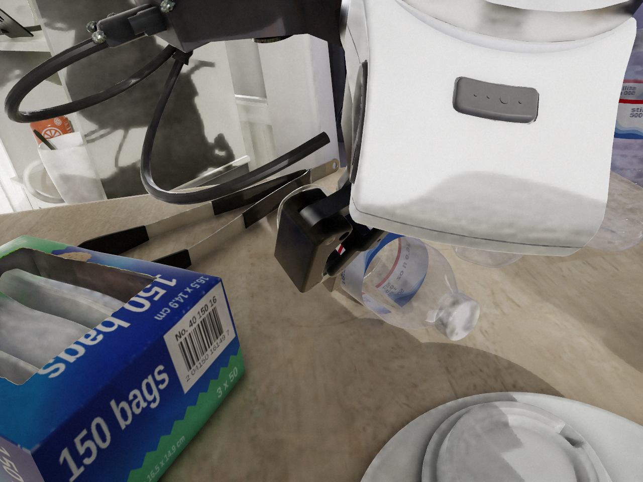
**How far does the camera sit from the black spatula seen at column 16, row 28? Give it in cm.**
Around 69.8 centimeters.

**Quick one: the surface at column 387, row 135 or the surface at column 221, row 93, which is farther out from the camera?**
The surface at column 221, row 93.

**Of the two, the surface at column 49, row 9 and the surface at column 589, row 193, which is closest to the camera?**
It's the surface at column 589, row 193.

